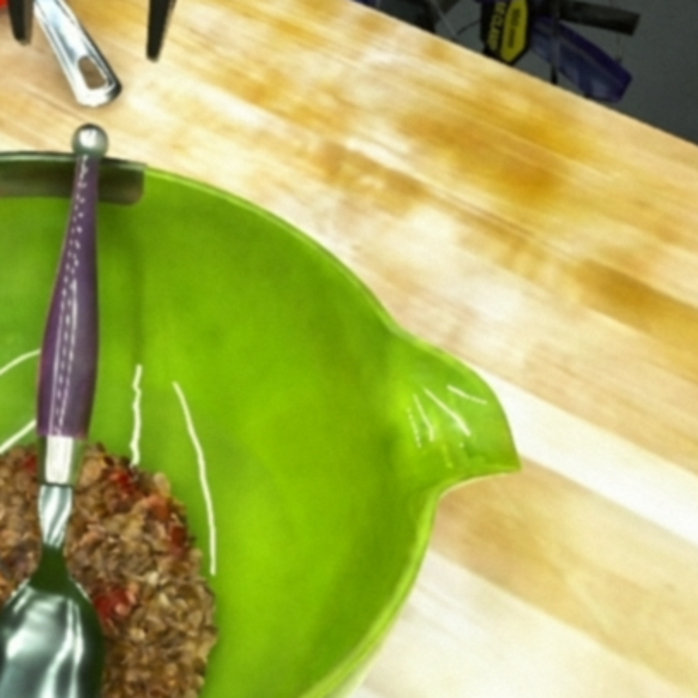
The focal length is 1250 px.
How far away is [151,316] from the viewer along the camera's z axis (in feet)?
1.209

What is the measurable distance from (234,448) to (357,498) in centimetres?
5.0

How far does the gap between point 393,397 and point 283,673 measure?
3.01 inches

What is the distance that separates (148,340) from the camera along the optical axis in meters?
0.371

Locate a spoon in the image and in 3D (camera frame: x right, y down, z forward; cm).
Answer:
[35,697], at (-8.1, 9.0, 31.1)

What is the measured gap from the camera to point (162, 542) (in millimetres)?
348

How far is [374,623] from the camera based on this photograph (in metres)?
0.255

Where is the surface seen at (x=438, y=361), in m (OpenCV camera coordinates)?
(0.022, 0.003, 0.316)

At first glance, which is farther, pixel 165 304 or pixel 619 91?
pixel 619 91

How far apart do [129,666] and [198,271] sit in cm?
11.4

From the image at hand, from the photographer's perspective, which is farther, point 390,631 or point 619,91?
point 619,91

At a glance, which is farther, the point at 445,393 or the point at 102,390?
the point at 102,390

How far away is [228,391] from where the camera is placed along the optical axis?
1.202 ft

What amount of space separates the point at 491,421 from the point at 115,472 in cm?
11.5

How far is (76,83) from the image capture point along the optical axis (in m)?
0.502

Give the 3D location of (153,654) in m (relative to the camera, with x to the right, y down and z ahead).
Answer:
(-0.052, 0.082, 0.325)

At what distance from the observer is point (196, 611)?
338 millimetres

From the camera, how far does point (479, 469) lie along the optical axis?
0.308 metres
